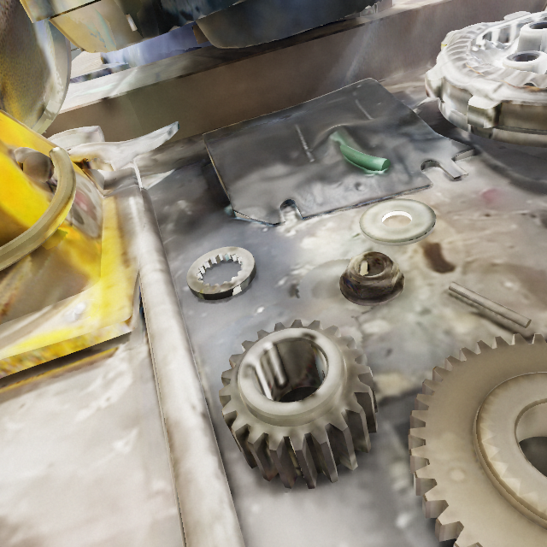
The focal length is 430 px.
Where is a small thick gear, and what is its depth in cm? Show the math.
Location: (329, 415)
Edge pixels: (267, 331), (336, 470)
Size in pixels = sqrt((336 - 267)^2 + (470 - 331)^2) = 155 px
Physical size: about 3.7 cm
Distance from the camera = focal length * physical size / size in pixels = 430 * 3.7 / 155 = 10.3 cm
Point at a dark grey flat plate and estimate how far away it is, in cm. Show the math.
Location: (311, 181)
Edge pixels: (220, 181), (427, 124)
Size in pixels = sqrt((427 - 220)^2 + (181 - 124)^2) = 215 px
Physical size: about 10.6 cm
Distance from the camera = focal length * physical size / size in pixels = 430 * 10.6 / 215 = 21.2 cm
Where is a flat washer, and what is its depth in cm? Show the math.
Location: (405, 236)
Edge pixels: (358, 222), (435, 222)
Size in pixels = 435 - 358 = 77 px
Physical size: about 2.9 cm
Distance from the camera = focal length * physical size / size in pixels = 430 * 2.9 / 77 = 16.2 cm
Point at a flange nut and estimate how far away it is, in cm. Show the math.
Location: (365, 291)
Edge pixels: (340, 278), (404, 278)
Size in pixels = 404 - 340 = 64 px
Physical size: about 2.2 cm
Distance from the camera = focal length * physical size / size in pixels = 430 * 2.2 / 64 = 14.8 cm
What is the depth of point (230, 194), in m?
0.205
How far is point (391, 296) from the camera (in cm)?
14.0
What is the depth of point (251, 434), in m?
0.096
